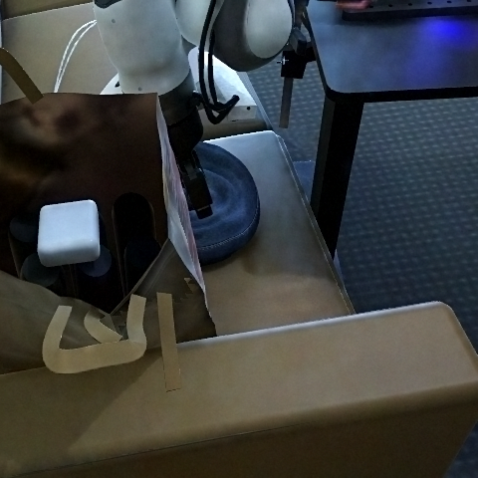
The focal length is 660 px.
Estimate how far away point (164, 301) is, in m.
0.472
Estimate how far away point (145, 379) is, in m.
0.592
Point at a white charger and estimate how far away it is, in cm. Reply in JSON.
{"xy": [81, 237], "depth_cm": 64.4}
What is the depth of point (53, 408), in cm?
57.8
